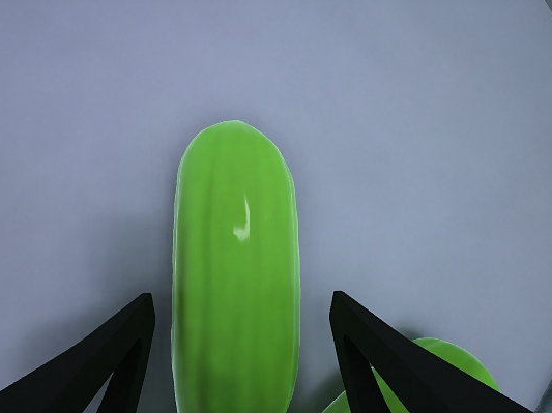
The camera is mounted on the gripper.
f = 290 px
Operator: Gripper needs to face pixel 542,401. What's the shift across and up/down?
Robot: Right by 193 millimetres / down by 117 millimetres.
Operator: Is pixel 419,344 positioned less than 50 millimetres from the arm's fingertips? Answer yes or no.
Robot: No.
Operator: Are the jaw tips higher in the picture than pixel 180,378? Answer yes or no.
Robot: Yes.
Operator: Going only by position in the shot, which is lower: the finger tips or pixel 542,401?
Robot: Pixel 542,401.
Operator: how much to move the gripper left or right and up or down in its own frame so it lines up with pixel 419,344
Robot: Right by 82 millimetres / down by 37 millimetres.
